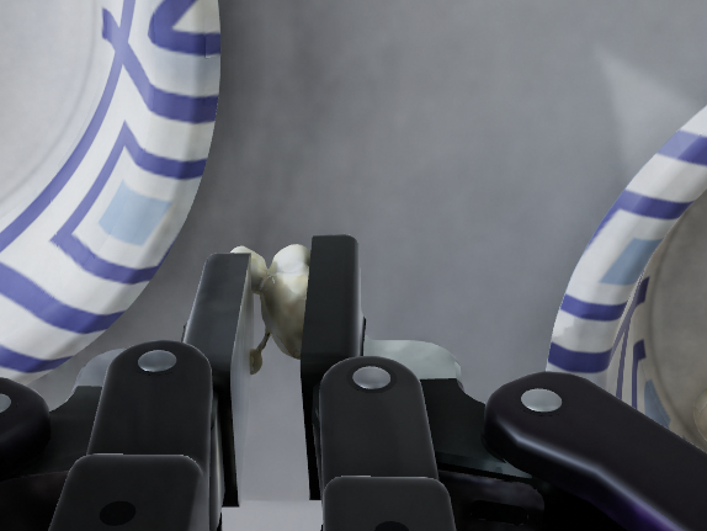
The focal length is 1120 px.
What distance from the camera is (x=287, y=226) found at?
229mm

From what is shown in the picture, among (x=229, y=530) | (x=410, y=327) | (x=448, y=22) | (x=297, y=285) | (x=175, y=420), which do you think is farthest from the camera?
(x=229, y=530)

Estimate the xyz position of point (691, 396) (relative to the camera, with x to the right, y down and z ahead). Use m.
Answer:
(0.073, 0.028, 0.244)

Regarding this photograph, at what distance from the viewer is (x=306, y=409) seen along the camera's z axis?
0.14 metres

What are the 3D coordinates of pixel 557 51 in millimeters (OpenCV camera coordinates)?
(39, -41, 212)

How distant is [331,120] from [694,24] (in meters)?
0.07

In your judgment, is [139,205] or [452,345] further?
[452,345]

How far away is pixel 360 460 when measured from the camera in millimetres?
113

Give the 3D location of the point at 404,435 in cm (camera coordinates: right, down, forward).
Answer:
(0.5, 1.8, 11.7)

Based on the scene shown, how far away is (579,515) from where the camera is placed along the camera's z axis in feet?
0.41

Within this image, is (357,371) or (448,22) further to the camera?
(448,22)

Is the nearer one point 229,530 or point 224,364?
point 224,364

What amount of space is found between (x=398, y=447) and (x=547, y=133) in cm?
11.9

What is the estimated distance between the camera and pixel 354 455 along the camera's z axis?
0.11 meters

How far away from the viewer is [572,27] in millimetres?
210

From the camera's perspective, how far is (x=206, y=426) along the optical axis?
118 millimetres

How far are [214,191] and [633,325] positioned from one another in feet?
0.29

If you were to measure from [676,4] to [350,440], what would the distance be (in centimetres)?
12.9

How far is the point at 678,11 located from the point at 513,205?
49 mm

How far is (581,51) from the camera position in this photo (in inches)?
8.34

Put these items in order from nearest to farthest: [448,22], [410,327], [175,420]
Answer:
[175,420]
[448,22]
[410,327]

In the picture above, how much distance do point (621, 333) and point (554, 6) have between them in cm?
6.3

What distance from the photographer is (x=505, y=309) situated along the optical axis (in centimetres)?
23.7
